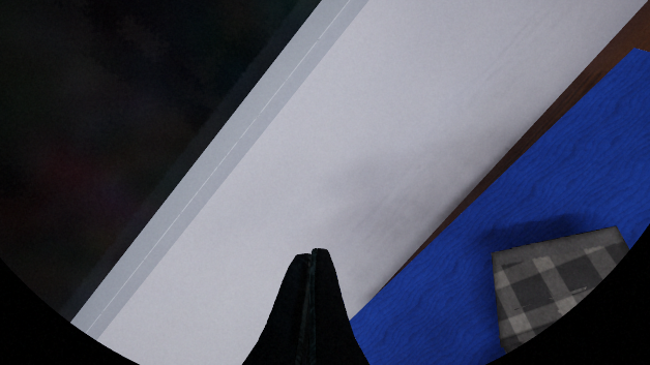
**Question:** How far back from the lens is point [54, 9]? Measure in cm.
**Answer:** Maybe 36.6cm.

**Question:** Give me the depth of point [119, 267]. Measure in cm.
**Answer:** Roughly 50.7cm.

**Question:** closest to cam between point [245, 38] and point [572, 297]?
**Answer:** It's point [572, 297].

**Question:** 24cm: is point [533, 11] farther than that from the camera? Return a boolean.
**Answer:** true

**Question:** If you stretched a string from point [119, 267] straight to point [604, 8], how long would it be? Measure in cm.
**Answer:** roughly 75.8cm

